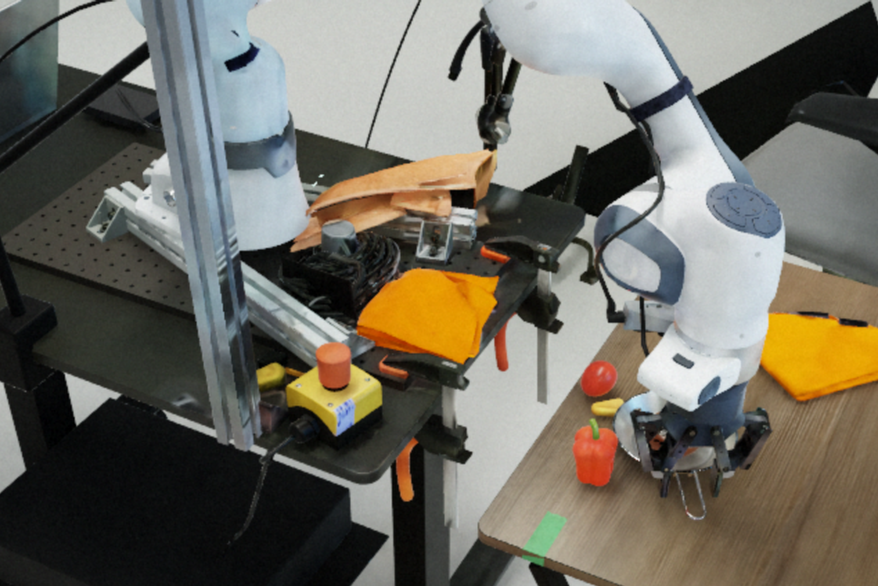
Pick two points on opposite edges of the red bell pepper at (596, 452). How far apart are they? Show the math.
Physical span ≈ 4.4 cm
Edges: (573, 448), (614, 455)
Apparent span = √((614 − 573)² + (455 − 448)²) = 42 px
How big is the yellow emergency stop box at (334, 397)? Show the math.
Physical span ≈ 10.4 cm
Edges: (294, 434), (363, 371)
Apparent span = √((363 − 294)² + (434 − 371)²) = 93 px
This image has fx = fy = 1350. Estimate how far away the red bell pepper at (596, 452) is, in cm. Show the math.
Distance from the camera = focal length × physical span ÷ apparent span = 1350 × 4.4 ÷ 42 = 141.4 cm
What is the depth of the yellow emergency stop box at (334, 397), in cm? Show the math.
Distance from the camera = focal length × physical span ÷ apparent span = 1350 × 10.4 ÷ 93 = 151.0 cm
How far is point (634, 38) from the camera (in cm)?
123.9
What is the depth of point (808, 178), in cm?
244.5
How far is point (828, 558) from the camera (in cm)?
137.2
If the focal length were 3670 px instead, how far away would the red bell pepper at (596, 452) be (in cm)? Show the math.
Distance from the camera = focal length × physical span ÷ apparent span = 3670 × 4.4 ÷ 42 = 384.5 cm
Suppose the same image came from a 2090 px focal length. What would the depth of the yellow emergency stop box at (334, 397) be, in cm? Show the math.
Distance from the camera = focal length × physical span ÷ apparent span = 2090 × 10.4 ÷ 93 = 233.7 cm
